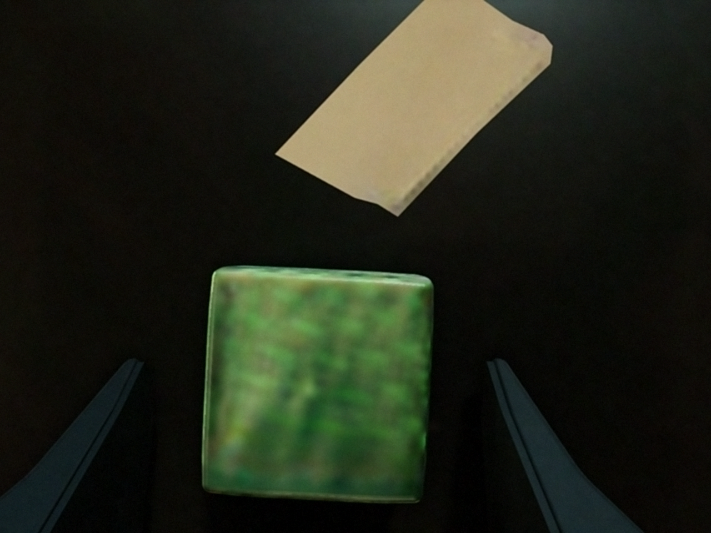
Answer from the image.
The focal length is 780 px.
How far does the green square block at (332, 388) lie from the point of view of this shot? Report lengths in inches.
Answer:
~4.0 in
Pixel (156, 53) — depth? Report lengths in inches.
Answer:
~5.1 in
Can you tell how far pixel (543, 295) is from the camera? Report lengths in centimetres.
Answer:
~13.1 cm
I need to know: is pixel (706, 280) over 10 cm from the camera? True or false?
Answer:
true
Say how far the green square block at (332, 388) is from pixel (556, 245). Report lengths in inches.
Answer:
~2.0 in
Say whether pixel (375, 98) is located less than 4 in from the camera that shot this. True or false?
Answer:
false
